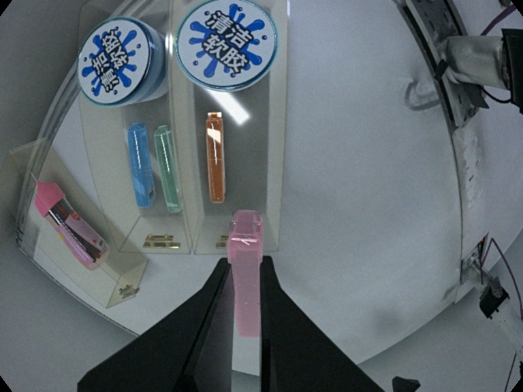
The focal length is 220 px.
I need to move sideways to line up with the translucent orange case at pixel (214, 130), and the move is 34 mm left.
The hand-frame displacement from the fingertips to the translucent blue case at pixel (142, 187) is 110 mm left, 34 mm up and 104 mm forward.
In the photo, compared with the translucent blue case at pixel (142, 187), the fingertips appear lower.
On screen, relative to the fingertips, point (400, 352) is lower.
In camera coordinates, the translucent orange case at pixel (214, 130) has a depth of 182 mm.
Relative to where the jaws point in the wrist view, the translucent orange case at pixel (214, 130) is 84 mm up.
